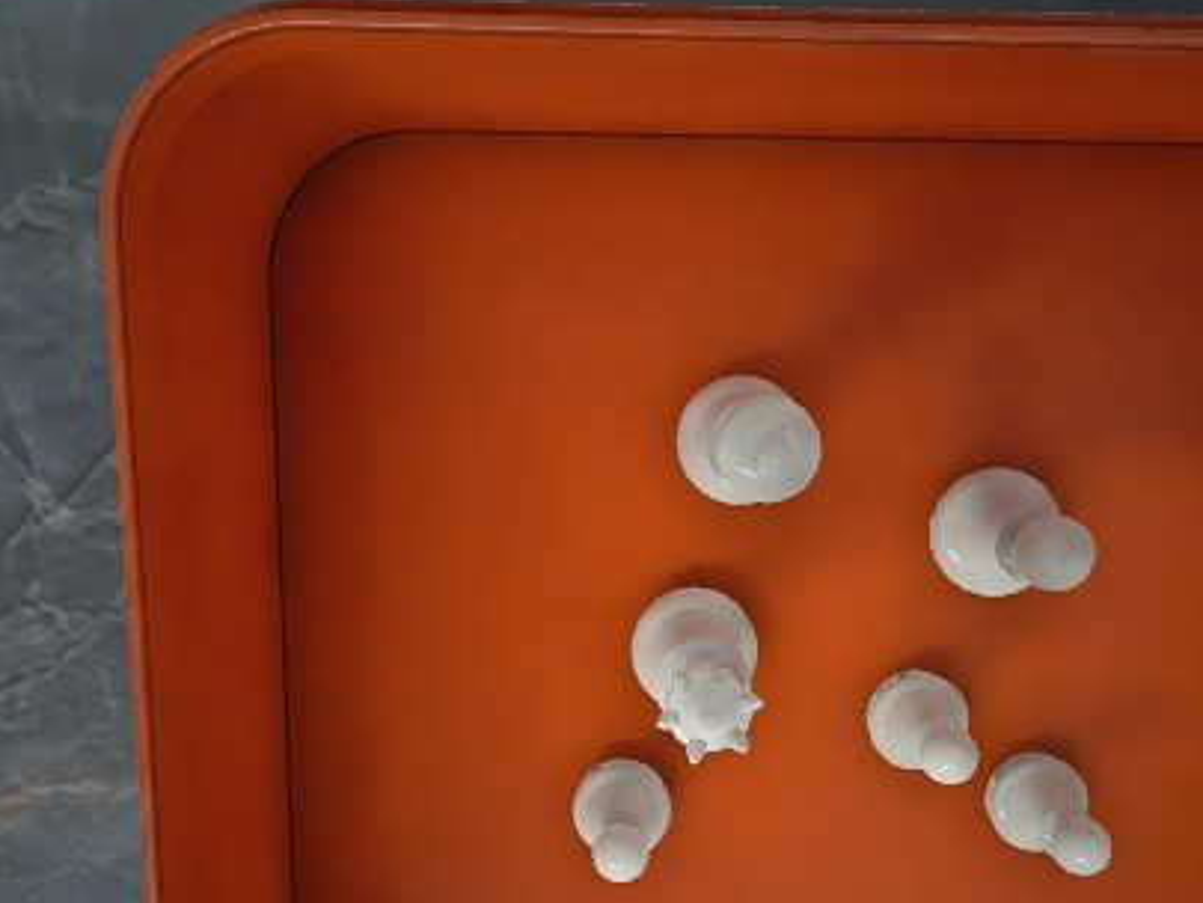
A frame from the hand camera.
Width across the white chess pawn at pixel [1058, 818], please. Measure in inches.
To grasp the white chess pawn at pixel [1058, 818], the gripper must open about 0.6 inches.
